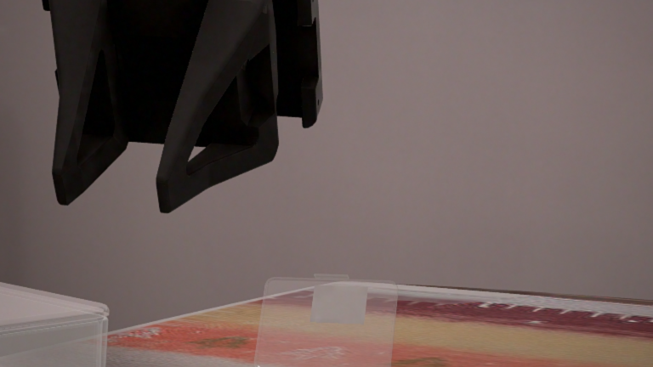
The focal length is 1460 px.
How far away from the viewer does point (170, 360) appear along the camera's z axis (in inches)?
34.41

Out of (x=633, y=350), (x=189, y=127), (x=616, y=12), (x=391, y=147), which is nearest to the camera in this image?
(x=189, y=127)

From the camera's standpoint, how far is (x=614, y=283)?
1.831 meters

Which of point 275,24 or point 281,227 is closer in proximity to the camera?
point 275,24

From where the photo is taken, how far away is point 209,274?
7.013ft

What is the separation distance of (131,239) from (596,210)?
0.734m

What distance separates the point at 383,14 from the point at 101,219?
57.0 cm

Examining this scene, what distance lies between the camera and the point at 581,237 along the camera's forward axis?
1.849m

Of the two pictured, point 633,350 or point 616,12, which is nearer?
point 633,350

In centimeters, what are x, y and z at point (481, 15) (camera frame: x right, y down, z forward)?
(20.1, -21.8, 189.5)

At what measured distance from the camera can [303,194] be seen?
2.049m

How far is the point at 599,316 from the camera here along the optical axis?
1.027m

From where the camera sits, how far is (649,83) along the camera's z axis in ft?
5.877

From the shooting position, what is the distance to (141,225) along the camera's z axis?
2193mm

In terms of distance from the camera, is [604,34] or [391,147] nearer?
[604,34]

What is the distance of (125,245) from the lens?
221.1cm

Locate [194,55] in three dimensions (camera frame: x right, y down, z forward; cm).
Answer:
(-4.5, -4.3, 49.4)

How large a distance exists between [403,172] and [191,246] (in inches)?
14.50

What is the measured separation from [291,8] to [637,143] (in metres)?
1.330

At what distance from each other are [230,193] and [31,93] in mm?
398

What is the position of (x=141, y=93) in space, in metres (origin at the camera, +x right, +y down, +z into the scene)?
(-0.069, -0.034, 0.548)

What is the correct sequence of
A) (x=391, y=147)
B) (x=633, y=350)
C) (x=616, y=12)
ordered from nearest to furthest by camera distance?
1. (x=633, y=350)
2. (x=616, y=12)
3. (x=391, y=147)

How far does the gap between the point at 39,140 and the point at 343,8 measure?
57.6 cm
